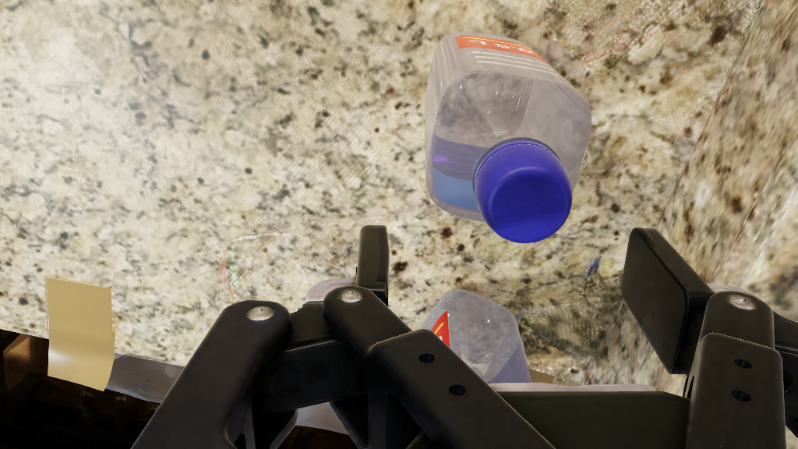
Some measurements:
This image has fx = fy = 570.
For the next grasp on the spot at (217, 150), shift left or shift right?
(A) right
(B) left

B

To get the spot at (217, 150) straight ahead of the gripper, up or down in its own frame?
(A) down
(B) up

A

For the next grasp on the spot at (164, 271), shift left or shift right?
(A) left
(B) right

A

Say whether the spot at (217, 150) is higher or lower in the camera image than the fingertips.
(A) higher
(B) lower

A

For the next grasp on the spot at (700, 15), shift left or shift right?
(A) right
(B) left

A

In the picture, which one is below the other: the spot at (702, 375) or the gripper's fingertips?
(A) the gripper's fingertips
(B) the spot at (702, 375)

B

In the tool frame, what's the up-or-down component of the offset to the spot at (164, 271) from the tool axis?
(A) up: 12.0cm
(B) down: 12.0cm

B

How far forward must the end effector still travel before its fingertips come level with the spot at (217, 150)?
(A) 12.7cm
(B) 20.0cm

B

